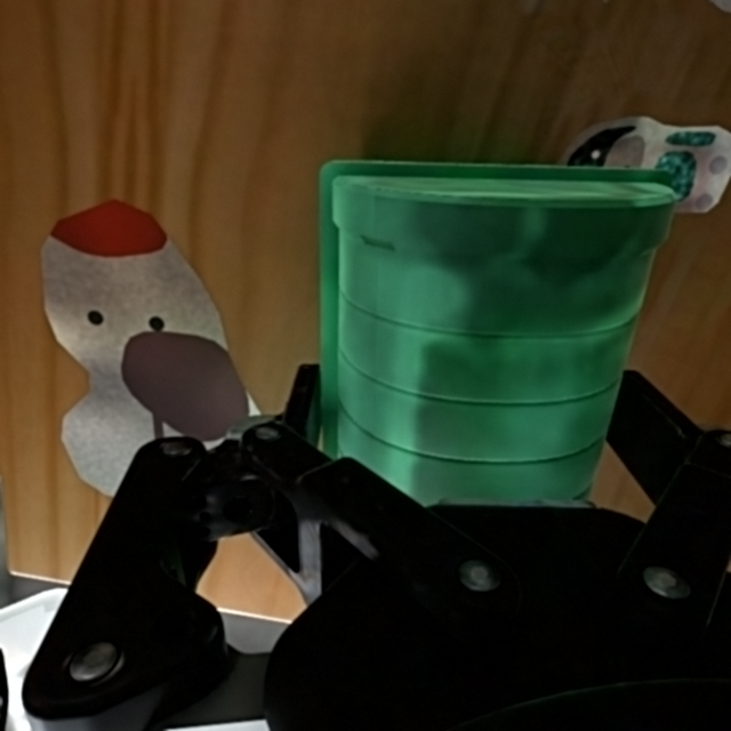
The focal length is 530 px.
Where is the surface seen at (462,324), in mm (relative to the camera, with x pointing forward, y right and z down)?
(101, 18, -8)

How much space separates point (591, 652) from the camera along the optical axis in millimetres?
71

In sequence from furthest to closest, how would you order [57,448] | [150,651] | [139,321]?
[57,448]
[139,321]
[150,651]

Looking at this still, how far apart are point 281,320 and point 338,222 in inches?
4.19

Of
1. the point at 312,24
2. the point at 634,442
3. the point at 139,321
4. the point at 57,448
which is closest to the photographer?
the point at 634,442

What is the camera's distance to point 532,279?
0.10 meters

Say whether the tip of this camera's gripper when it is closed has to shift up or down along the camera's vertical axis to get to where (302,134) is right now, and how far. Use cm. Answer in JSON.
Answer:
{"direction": "up", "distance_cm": 8.5}

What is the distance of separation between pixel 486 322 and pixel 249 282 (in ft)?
0.42

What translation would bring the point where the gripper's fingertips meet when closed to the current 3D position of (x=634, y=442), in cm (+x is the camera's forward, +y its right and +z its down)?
(-3.0, 4.3, 1.7)

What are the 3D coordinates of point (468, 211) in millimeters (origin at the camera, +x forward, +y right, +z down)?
(91, 18, -26)

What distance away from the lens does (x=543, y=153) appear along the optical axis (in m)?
0.19

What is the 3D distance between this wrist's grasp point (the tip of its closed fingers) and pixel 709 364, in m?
0.12

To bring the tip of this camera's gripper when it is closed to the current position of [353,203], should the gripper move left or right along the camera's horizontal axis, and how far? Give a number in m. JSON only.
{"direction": "left", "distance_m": 0.032}

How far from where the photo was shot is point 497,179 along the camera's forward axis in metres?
0.12

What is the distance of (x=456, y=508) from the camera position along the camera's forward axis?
97mm

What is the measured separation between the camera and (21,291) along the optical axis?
21.0 cm

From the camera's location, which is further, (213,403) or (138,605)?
(213,403)

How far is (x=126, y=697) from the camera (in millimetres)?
64

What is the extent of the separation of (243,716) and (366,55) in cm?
18.3

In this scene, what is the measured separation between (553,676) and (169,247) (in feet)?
0.61

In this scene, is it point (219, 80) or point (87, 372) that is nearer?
point (219, 80)

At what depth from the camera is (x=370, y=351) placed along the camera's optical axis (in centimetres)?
11.4

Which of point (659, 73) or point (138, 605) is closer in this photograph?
point (138, 605)

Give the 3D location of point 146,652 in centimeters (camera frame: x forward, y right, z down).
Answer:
(6.7, -2.8, 3.6)

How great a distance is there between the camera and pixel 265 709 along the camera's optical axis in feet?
0.22

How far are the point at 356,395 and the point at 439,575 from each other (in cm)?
5.6

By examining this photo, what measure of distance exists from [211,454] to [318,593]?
0.04 metres
